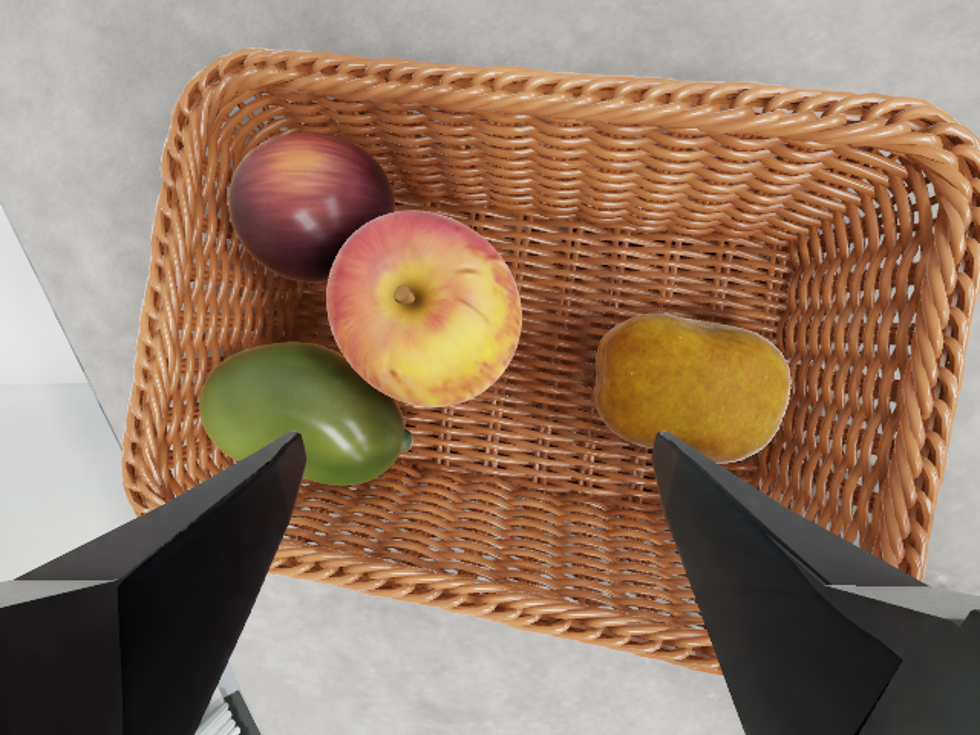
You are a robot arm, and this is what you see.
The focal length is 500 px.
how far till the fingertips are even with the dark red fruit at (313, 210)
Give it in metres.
~0.087 m
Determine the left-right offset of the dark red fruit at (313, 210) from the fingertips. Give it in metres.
0.063 m to the left
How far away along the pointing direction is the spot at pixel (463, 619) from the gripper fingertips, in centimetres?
~5.9 cm
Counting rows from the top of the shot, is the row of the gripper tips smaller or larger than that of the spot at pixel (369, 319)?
Larger
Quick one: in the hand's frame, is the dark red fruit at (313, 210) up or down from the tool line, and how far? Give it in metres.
0.046 m up
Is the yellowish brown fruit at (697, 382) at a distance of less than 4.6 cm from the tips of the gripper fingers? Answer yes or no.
No
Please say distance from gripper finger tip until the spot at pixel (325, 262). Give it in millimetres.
~114 mm
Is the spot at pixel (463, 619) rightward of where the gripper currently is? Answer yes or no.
No
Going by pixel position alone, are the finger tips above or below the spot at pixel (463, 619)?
Above
